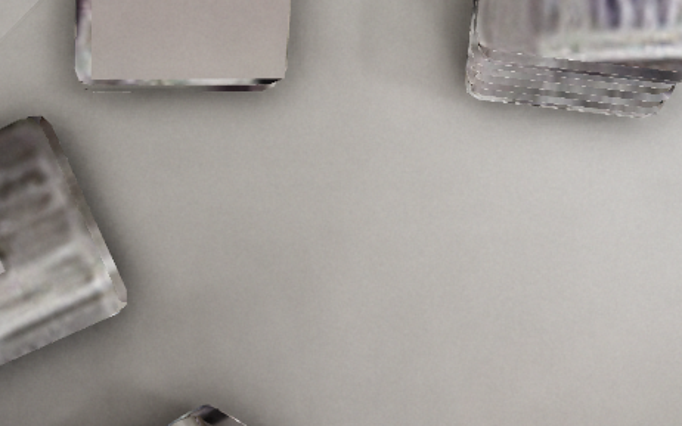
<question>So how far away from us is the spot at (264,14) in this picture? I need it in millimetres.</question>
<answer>around 244 millimetres</answer>
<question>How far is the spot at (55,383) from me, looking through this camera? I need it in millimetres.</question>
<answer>around 258 millimetres</answer>
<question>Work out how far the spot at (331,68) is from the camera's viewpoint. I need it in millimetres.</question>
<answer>around 265 millimetres</answer>
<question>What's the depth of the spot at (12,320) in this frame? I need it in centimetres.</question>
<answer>around 24.6 centimetres</answer>
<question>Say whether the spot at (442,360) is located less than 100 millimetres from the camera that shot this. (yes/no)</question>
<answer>no</answer>
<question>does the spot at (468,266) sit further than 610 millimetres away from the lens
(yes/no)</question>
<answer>no</answer>
